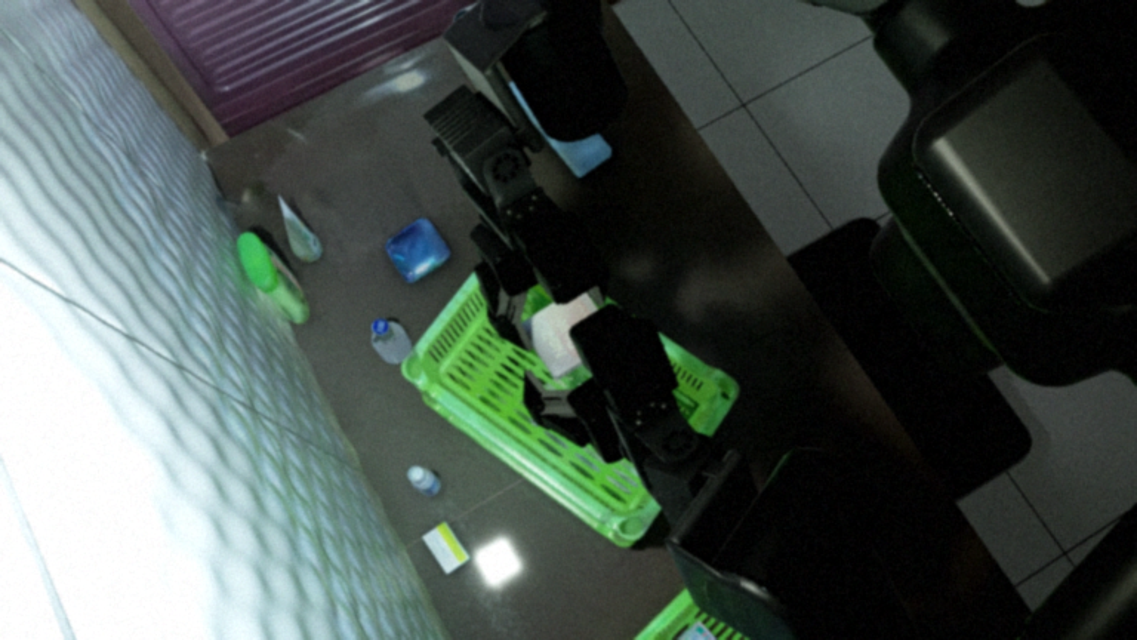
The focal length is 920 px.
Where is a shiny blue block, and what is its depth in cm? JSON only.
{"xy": [418, 243], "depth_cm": 118.7}
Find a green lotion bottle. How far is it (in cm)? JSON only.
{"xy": [293, 297], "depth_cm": 111.2}
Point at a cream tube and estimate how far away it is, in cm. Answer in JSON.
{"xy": [295, 230], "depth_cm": 111.9}
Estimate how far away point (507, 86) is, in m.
0.663
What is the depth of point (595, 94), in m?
0.703
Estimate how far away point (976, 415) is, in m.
1.758
